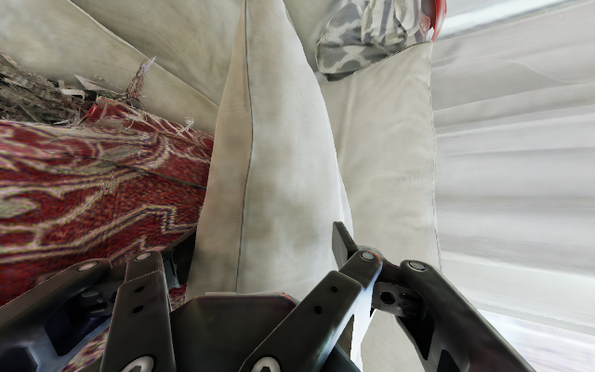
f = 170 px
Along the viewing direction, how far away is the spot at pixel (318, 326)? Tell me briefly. Roughly 4.3 cm from the viewpoint.
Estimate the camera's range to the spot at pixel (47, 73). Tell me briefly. About 9.7 cm from the camera.
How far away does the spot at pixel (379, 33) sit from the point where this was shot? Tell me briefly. Depth: 49.1 cm.
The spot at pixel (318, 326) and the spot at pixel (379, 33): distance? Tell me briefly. 68.7 cm
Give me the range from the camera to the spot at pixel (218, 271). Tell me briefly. I'd say 8.6 cm.
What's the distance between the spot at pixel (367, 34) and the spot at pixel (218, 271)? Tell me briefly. Looks like 66.8 cm.
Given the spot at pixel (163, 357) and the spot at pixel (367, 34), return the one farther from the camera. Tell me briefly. My answer is the spot at pixel (367, 34).
